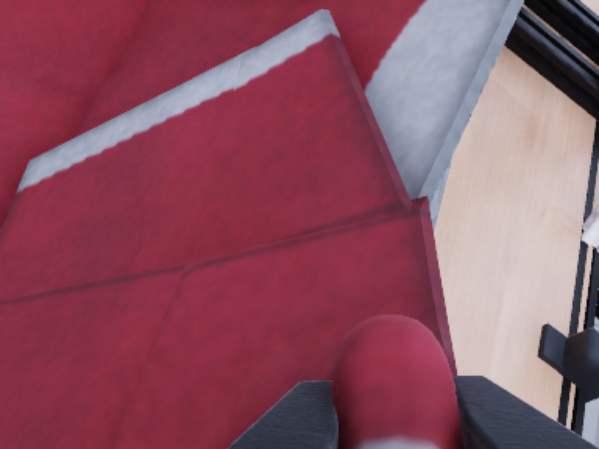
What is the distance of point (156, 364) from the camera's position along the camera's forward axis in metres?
0.170

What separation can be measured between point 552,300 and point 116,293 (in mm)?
401

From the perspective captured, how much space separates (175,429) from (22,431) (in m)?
0.041

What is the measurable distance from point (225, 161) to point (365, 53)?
1.57 inches

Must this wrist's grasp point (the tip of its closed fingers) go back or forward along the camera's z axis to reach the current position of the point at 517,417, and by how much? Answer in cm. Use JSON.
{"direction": "back", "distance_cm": 1.8}

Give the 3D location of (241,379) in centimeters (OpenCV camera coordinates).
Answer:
(-0.9, 2.5, 15.3)

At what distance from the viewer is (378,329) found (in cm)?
10.2

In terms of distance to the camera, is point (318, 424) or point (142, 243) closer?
point (318, 424)

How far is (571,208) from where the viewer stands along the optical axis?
1.977 ft

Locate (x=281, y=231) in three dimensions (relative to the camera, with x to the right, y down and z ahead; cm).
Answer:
(-0.3, 0.1, 18.2)

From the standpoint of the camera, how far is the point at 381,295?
0.151 metres

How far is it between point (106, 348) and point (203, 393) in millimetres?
35

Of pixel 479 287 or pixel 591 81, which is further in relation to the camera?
pixel 591 81

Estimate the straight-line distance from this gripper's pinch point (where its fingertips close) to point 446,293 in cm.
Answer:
40.2

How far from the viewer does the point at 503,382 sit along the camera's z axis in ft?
1.641

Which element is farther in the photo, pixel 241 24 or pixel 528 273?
pixel 528 273

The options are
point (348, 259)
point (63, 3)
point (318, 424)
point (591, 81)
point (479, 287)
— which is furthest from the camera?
point (591, 81)

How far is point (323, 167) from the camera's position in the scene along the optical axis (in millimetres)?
187

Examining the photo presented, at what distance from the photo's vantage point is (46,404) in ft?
0.592

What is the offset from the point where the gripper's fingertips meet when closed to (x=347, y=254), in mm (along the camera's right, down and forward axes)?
(-2, -18, 56)

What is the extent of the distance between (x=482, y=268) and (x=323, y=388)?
1.440 ft

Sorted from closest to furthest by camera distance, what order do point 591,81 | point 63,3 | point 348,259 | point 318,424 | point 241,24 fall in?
point 318,424, point 348,259, point 241,24, point 63,3, point 591,81

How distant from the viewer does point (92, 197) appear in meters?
0.230

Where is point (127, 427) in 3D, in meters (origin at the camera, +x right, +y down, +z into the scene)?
(-0.029, 0.034, 0.161)

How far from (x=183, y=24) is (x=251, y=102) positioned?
0.072 meters

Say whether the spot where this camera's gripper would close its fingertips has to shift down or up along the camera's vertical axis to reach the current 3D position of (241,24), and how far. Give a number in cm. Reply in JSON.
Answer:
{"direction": "up", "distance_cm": 7.6}

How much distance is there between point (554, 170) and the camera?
610 mm
